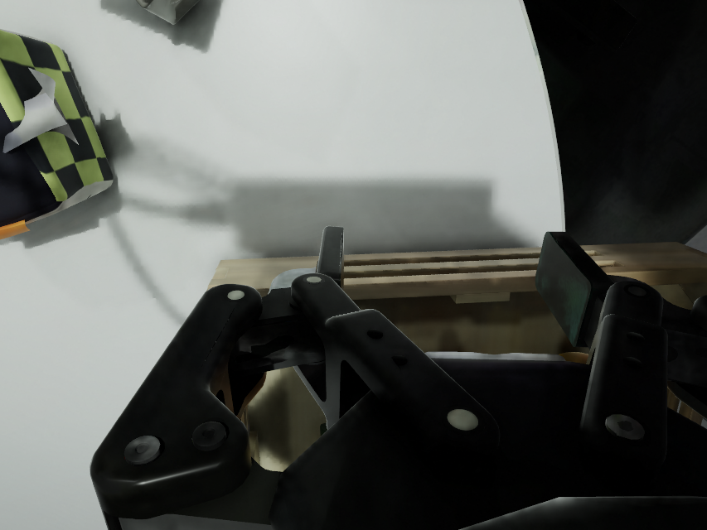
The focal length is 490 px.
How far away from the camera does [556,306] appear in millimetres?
153

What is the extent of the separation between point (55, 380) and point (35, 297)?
0.192 feet

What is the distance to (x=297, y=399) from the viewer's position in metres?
0.332

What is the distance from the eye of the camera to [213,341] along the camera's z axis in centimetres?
10.1

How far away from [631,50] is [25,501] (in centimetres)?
120.9

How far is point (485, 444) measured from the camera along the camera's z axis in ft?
0.240

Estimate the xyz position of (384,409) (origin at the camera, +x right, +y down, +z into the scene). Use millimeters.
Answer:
(6, 26, 88)

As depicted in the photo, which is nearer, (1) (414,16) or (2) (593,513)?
(2) (593,513)

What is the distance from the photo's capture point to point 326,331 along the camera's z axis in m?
0.105

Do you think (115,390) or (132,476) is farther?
(115,390)

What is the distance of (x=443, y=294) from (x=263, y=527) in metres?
0.202

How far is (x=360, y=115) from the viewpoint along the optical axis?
282 mm

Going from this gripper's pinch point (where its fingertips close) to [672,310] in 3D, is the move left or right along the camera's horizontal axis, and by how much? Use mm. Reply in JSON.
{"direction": "right", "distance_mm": 51}

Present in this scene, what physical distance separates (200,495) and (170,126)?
0.242 metres

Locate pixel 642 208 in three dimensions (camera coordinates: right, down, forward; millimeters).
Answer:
(661, -130, 1128)

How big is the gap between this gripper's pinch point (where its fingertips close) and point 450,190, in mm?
137

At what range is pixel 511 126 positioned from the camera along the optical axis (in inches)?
11.57

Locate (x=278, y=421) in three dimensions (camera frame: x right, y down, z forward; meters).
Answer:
(-0.052, 0.108, 0.336)

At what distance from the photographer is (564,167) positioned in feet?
3.531

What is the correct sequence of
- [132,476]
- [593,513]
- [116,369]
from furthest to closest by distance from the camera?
[116,369] → [132,476] → [593,513]

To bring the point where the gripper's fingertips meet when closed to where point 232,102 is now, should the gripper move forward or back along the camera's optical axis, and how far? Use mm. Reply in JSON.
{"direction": "forward", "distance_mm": 98}

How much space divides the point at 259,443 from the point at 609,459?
0.301m

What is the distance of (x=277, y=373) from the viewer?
32.4 cm

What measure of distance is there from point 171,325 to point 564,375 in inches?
10.52

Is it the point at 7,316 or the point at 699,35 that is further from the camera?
the point at 699,35

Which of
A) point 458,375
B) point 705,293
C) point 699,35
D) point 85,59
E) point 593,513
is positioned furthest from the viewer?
point 699,35

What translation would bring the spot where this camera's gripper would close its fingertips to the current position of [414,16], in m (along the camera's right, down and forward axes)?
(0.004, -0.130, 0.094)
